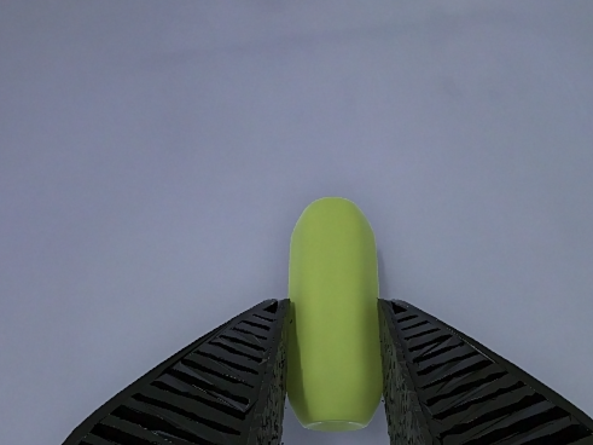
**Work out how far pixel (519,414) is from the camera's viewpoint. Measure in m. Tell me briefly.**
Pixel (519,414) appears at a camera distance of 0.068m.

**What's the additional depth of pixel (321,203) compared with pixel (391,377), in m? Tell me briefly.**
Relative to the camera, pixel (321,203) is deeper than pixel (391,377) by 0.029m.

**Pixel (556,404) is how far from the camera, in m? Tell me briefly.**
Pixel (556,404) is at a depth of 0.070m.

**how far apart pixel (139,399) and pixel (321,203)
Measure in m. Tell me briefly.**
The straight-line distance between pixel (139,399) and pixel (321,203) is 0.059m.

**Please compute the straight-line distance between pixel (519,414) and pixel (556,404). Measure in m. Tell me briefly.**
In the real scene, pixel (519,414) and pixel (556,404) are separated by 0.007m, point to point.

